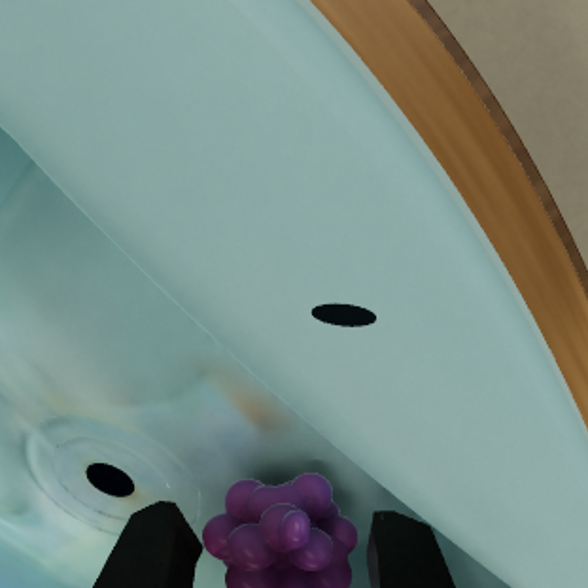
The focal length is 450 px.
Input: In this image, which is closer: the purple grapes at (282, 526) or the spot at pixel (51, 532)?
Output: The purple grapes at (282, 526)
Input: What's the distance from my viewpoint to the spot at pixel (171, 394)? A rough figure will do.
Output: Roughly 11 centimetres
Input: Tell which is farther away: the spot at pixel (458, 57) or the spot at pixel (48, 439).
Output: The spot at pixel (48, 439)
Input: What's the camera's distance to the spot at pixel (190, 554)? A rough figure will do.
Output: Roughly 10 centimetres
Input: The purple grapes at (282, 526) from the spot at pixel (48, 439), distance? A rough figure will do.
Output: Roughly 9 centimetres
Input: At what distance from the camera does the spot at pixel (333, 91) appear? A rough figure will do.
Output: Roughly 3 centimetres
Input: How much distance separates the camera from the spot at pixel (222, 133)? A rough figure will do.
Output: Roughly 3 centimetres
